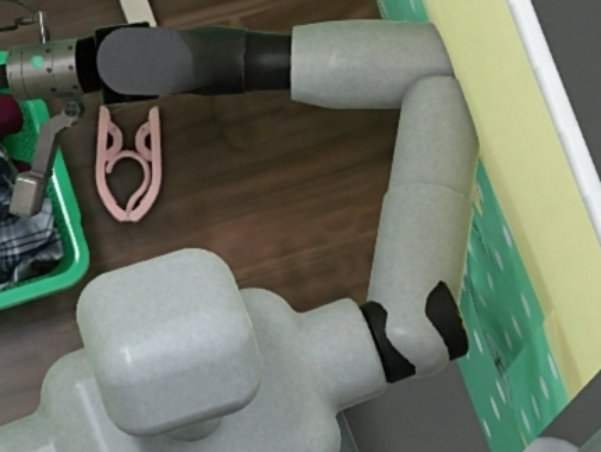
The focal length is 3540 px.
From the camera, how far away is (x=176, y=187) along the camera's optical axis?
12.894ft

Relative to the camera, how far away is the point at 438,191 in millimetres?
3465

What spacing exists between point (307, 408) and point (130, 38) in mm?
436

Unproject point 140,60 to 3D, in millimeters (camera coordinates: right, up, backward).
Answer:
(-160, 165, -3535)

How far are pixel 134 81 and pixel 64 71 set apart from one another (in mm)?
83

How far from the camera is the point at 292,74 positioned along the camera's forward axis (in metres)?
3.552

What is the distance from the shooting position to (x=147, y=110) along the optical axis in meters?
3.944

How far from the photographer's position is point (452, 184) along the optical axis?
3.477 metres

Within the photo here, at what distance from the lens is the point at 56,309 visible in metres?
3.899

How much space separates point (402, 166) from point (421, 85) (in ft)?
0.298

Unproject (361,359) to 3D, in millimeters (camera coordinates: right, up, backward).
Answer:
(59, -127, -3390)

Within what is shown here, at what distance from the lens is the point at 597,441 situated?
4.070 metres

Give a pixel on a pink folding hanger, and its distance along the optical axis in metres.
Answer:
(142, 156), 3.927 metres

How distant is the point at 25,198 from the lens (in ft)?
11.831

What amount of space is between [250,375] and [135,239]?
0.742 m
